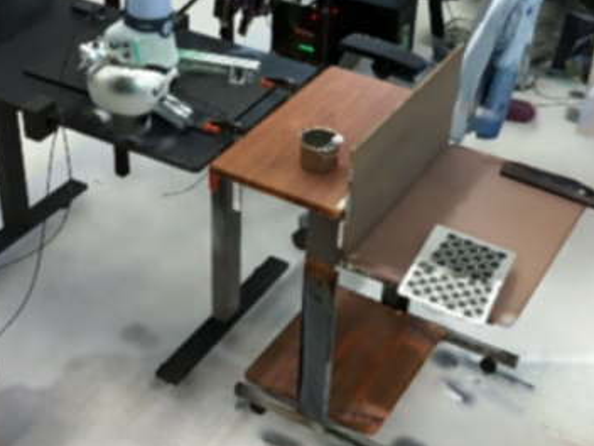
Q: How far back from the lens is the spot at x=429, y=164? Answer in a sentence.
A: That's 8.9 feet.
Q: Depth of the metal pot @ x=307, y=163 from the viewer? Tell me briefly.
A: 7.9 feet.
Q: Is the gap between the camera and the checkered board @ x=449, y=259 smaller than 16 feet?
A: Yes
